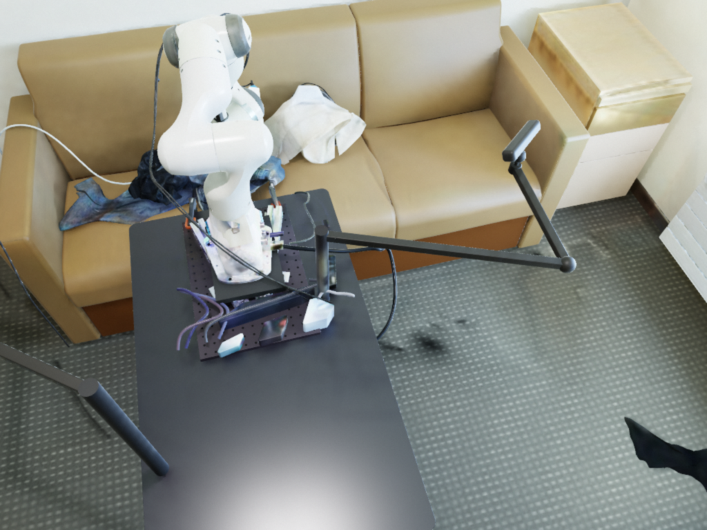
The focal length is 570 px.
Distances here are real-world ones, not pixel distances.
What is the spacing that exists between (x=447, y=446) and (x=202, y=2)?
1822mm

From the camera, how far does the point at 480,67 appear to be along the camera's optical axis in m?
2.33

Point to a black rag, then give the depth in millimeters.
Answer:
(649,450), 2050 millimeters

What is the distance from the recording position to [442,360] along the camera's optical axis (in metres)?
2.24

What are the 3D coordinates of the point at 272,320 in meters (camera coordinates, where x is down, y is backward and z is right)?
(0.142, -1.457, -0.208)

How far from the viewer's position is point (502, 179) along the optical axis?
2.22 metres

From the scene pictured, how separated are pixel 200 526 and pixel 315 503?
246 millimetres

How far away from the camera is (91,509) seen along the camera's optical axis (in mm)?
1896

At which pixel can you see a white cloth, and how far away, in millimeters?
[299,120], 2085 millimeters

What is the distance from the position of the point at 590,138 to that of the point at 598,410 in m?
1.06

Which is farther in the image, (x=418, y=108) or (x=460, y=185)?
(x=418, y=108)

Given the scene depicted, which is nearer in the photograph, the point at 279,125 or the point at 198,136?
the point at 198,136

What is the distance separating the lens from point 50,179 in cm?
201.1

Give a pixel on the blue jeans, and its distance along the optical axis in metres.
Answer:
(89, 205), 2.030 metres

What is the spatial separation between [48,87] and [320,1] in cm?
102.1

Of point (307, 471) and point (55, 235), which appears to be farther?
point (55, 235)

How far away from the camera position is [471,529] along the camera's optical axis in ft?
6.20

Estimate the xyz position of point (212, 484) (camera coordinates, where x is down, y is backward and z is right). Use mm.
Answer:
(485, -1260, -313)

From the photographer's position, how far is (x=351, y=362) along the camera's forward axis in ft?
4.71

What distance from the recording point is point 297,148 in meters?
2.12
